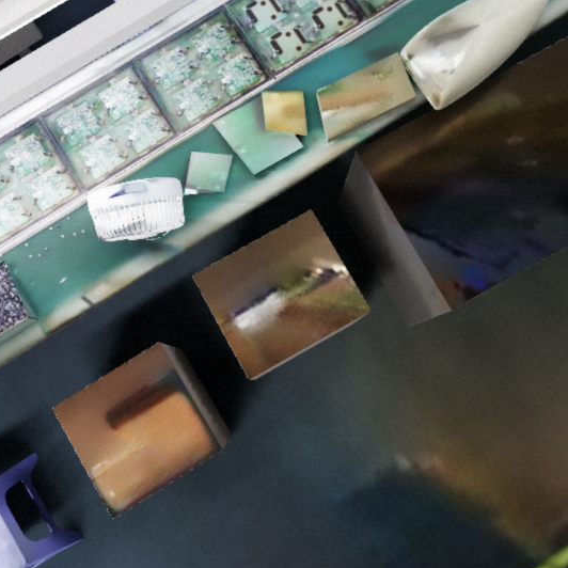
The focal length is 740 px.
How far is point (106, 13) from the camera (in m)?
1.053
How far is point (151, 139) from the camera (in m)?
2.109
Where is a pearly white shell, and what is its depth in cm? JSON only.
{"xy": [484, 21], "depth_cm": 197.7}
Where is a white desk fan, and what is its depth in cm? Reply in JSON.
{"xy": [135, 213], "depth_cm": 183.0}
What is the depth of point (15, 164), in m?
2.107
